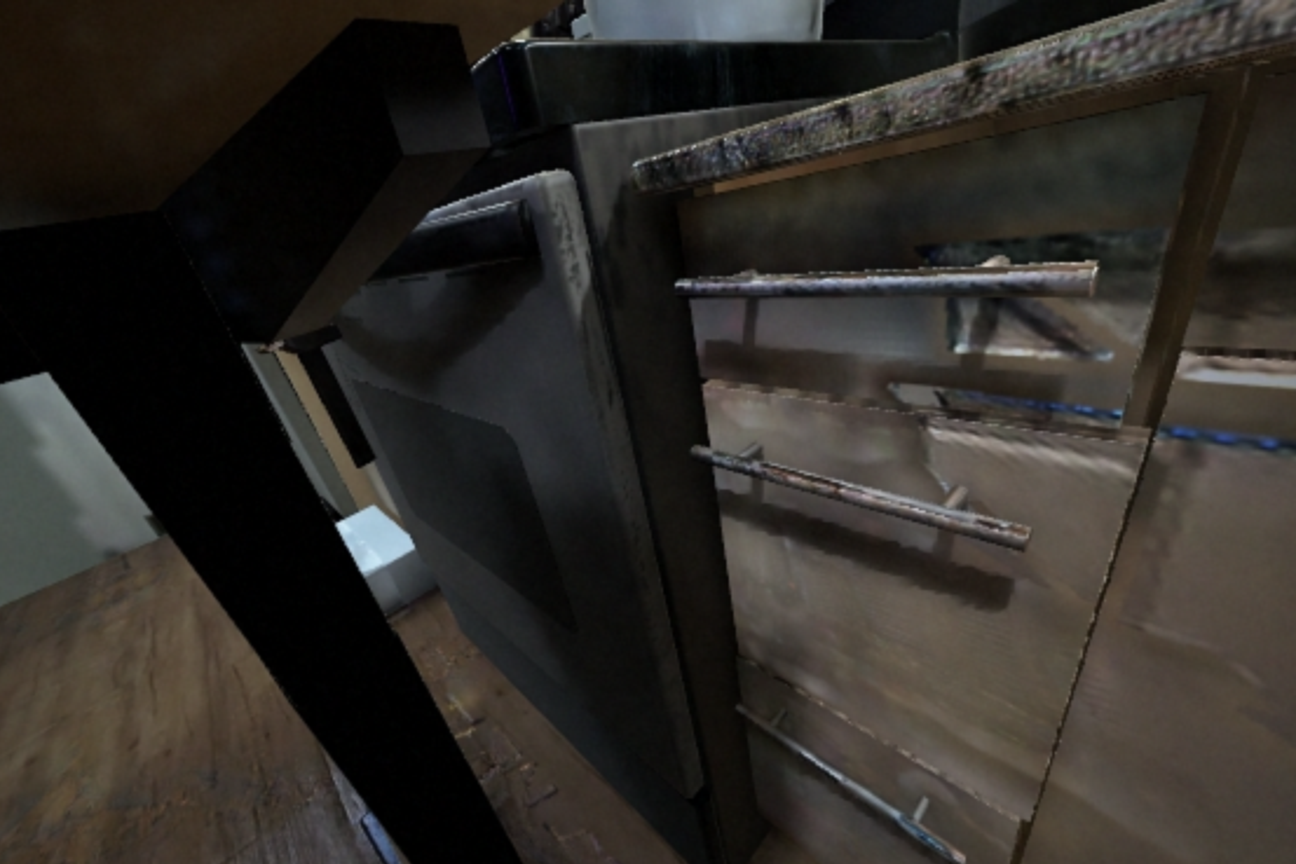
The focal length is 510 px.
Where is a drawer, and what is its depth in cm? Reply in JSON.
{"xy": [1034, 331], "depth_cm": 22.4}
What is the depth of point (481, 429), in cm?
49.8
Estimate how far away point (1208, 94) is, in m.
0.17
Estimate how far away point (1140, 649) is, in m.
0.25
